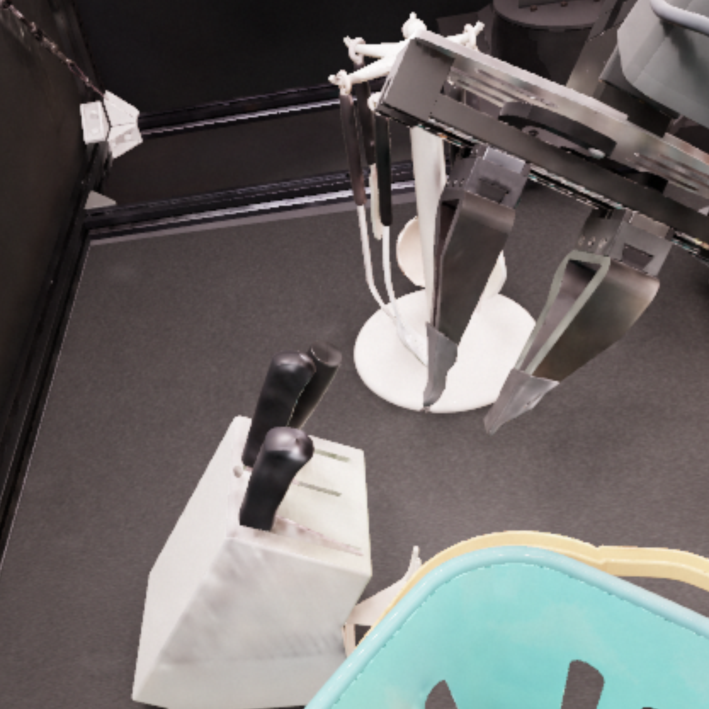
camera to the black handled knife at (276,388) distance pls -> 14.3 in
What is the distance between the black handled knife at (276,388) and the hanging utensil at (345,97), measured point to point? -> 7.6 in
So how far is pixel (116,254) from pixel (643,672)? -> 22.1 in
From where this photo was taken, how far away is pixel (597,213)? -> 13.9 in
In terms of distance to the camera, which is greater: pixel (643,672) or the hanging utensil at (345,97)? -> The hanging utensil at (345,97)
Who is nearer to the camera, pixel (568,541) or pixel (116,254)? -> Pixel (568,541)
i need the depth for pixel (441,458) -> 21.9 in
